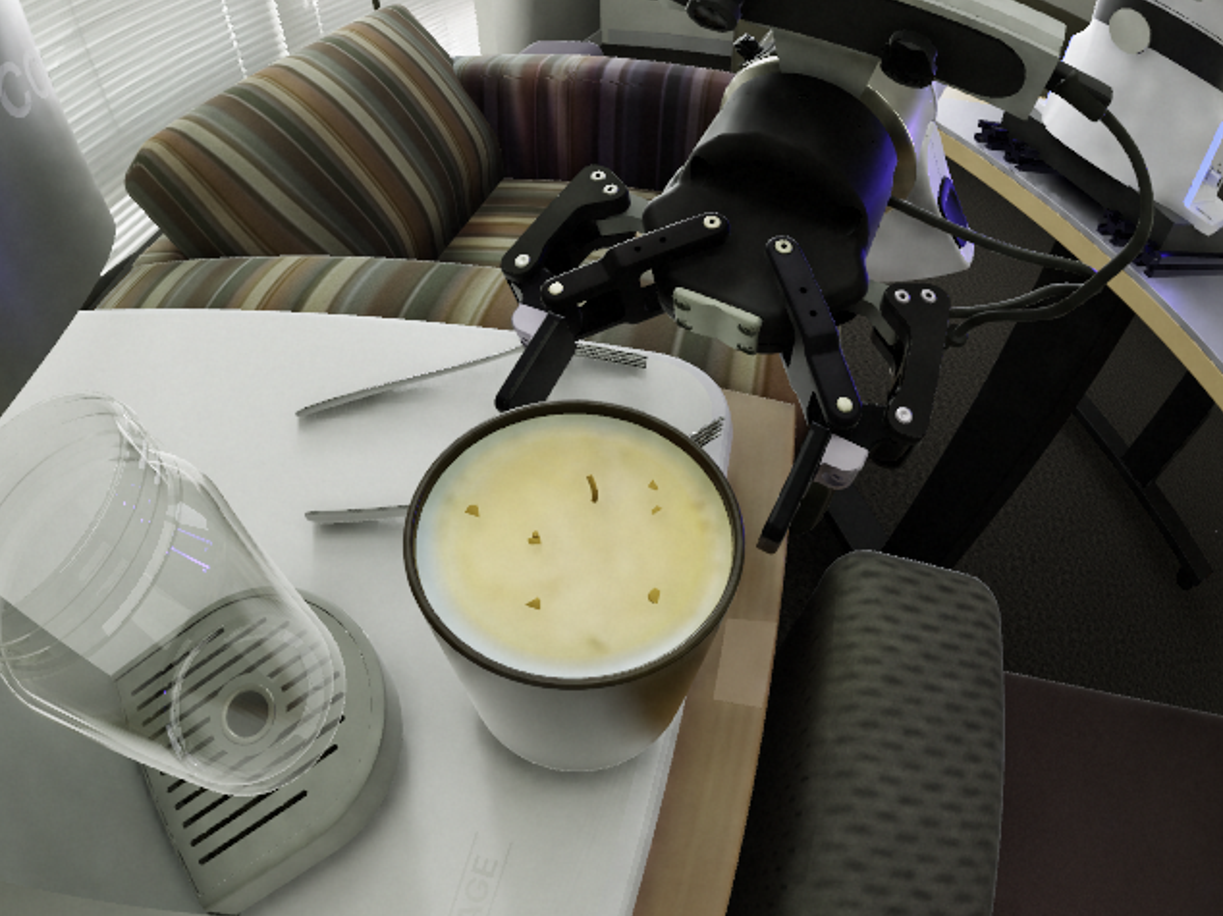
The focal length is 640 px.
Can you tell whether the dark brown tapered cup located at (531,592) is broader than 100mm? no
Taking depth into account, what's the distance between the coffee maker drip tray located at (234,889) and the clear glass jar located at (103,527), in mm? They're about 143mm apart.
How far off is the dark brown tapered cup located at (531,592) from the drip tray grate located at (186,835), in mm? Roughly 157mm.
